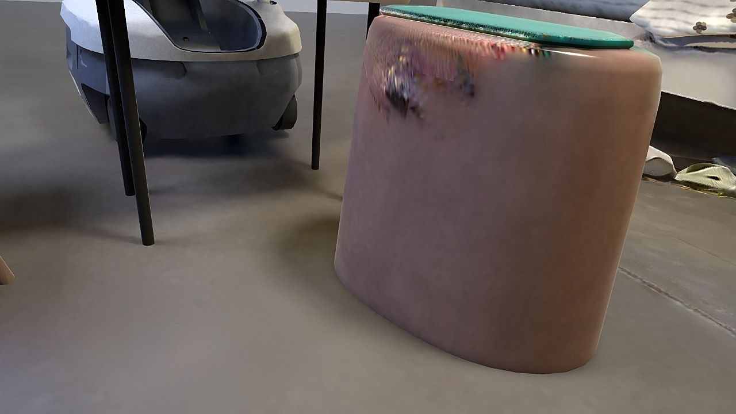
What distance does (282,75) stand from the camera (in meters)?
1.331

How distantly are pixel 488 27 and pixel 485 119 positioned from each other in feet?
0.368

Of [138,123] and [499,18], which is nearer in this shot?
[499,18]

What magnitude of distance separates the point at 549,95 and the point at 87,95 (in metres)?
1.191

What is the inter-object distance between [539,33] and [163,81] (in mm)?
930

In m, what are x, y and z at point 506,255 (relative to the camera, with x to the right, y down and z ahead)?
(0.182, 0.063, 0.629)

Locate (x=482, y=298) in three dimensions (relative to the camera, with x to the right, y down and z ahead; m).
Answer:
(0.159, 0.126, 0.662)

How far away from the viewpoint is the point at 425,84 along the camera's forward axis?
0.619 metres

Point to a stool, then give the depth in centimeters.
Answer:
[452, 257], 66.4 centimeters

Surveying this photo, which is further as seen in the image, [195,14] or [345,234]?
[195,14]

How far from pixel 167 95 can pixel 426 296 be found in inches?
33.17

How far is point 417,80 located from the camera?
2.053 ft

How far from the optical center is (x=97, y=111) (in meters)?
1.286

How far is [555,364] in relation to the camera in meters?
0.693

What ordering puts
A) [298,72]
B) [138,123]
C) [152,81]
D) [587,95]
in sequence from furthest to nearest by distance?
1. [298,72]
2. [152,81]
3. [138,123]
4. [587,95]

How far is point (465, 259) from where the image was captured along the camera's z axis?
654 millimetres

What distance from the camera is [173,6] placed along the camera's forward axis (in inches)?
56.05

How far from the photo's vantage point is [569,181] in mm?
580
